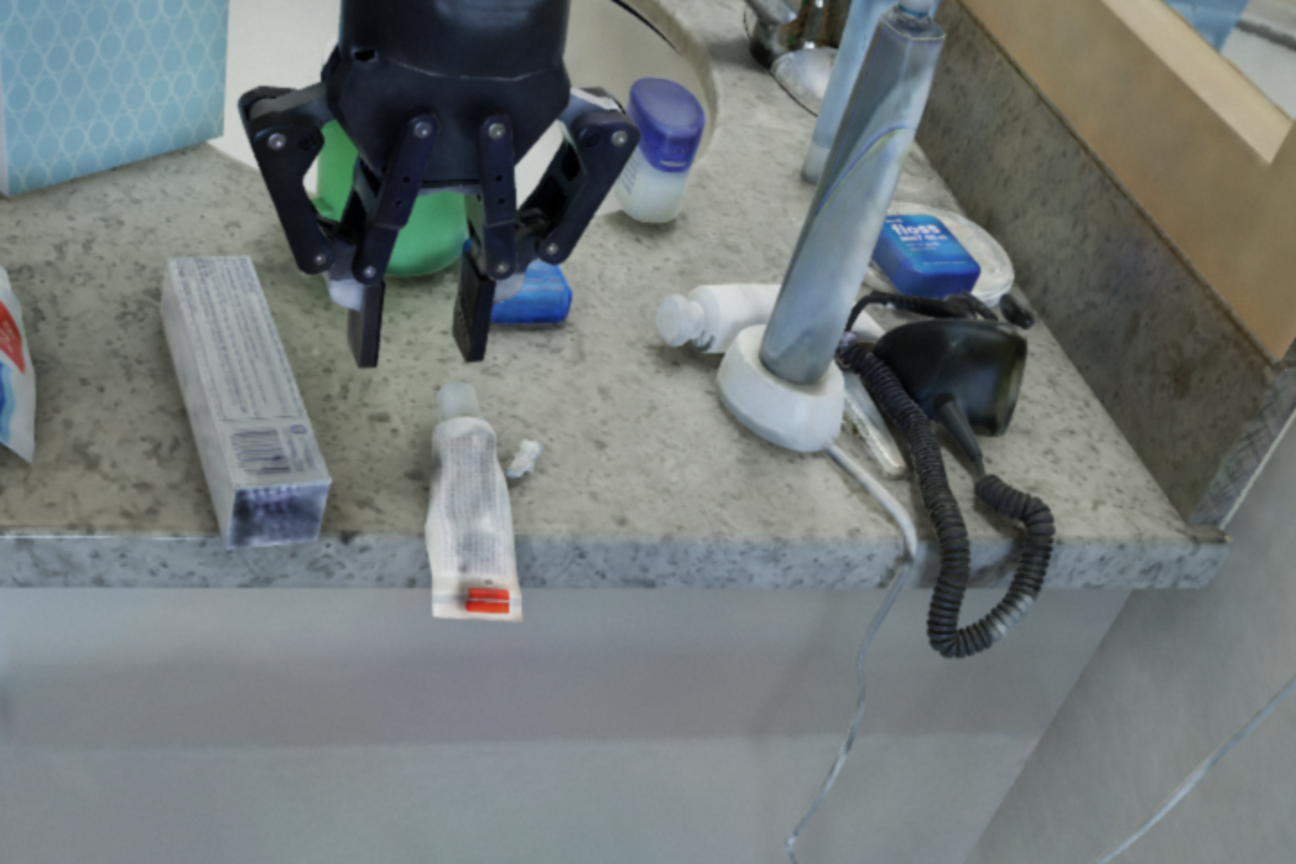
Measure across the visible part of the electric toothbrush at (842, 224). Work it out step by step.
True size ≈ 15.2 cm
Edges: (786, 381), (917, 18)
Size in the image = sqrt((917 - 786)^2 + (381 - 18)^2) = 386 px
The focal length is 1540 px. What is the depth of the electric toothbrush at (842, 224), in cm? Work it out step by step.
Depth = focal length * true size / size in the image = 1540 * 15.2 / 386 = 60.6 cm
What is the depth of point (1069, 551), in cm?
64.6
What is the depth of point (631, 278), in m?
0.731
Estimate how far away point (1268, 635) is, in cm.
64.3
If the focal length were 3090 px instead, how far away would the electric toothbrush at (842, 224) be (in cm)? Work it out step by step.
Depth = focal length * true size / size in the image = 3090 * 15.2 / 386 = 121.7 cm
